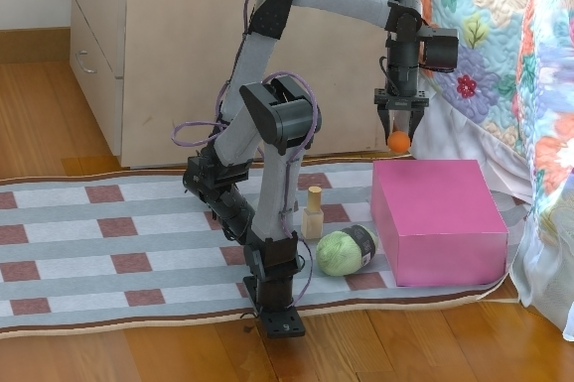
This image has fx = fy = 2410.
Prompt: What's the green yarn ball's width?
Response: About 0.08 m

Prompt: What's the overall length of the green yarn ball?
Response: About 0.12 m

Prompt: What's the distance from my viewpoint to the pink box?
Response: About 4.39 m

